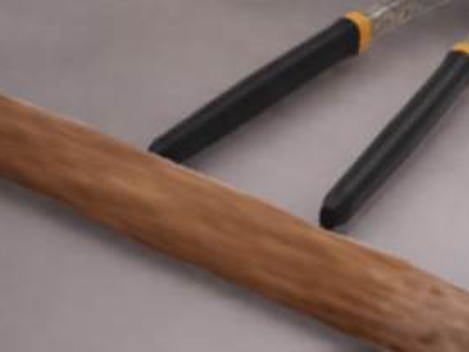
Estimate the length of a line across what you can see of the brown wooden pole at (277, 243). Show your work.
Real span ≈ 2.5 cm
Endpoints: (257, 294), (291, 212)
Apparent span = sqrt((291 - 257)^2 + (294 - 212)^2) = 89 px
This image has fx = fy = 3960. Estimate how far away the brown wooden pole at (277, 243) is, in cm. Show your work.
Depth = focal length * real span / apparent span = 3960 * 2.5 / 89 = 111.2 cm
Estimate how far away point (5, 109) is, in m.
1.154
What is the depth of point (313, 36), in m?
1.238
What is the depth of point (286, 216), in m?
1.108
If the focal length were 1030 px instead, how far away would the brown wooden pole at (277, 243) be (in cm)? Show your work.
Depth = focal length * real span / apparent span = 1030 * 2.5 / 89 = 28.9 cm
